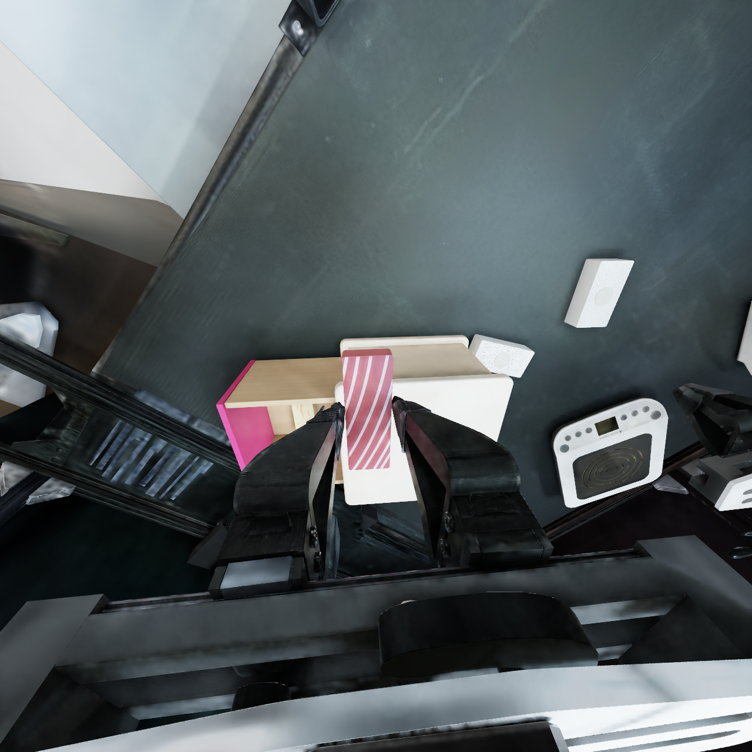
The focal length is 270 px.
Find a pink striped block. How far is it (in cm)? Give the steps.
Pixel: (372, 430)
Edges: (344, 410), (391, 408)
Apparent span = sqrt((391 - 344)^2 + (410 - 408)^2) = 47 px
Real span ≈ 2.5 cm
Depth = focal length * real span / apparent span = 270 * 2.5 / 47 = 14.4 cm
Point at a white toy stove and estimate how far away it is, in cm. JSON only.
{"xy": [619, 442], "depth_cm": 38.3}
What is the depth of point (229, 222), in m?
0.246
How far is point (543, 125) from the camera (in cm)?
22.9
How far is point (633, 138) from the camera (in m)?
0.239
